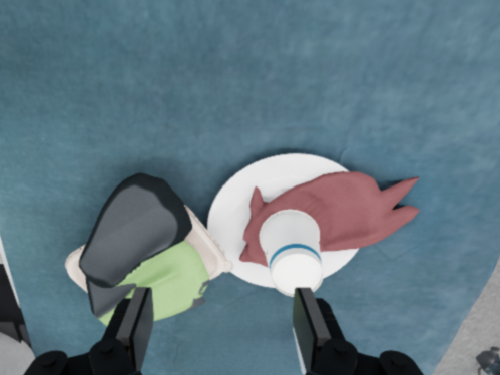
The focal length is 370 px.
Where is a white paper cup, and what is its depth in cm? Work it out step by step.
Position in the image: (302, 254)
Edges: (266, 258), (319, 245)
Apparent size = sqrt((319 - 266)^2 + (258 - 245)^2) = 55 px
Actual size ≈ 5.7 cm
Distance = focal length * actual size / apparent size = 370 * 5.7 / 55 = 38.3 cm
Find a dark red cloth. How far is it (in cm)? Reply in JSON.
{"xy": [364, 207], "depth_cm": 44.5}
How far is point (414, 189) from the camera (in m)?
0.461
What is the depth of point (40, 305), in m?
0.560
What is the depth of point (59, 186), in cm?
45.7
